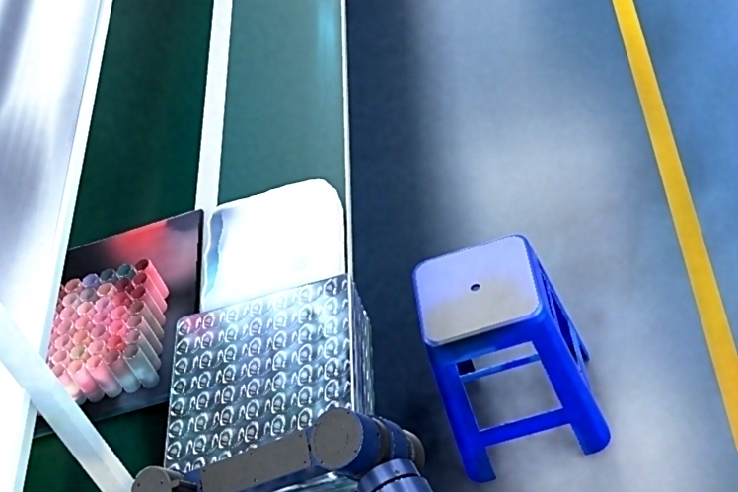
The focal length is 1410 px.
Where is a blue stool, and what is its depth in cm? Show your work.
Location: (450, 343)
Endpoints: (474, 246), (532, 433)
Span in pixels = √((532 - 474)² + (433 - 246)²) = 196 px
True span ≈ 45.1 cm
Depth = focal length × true span / span in pixels = 1410 × 45.1 / 196 = 324.4 cm
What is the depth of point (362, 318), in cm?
265.1
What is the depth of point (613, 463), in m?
3.239
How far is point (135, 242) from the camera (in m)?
3.162
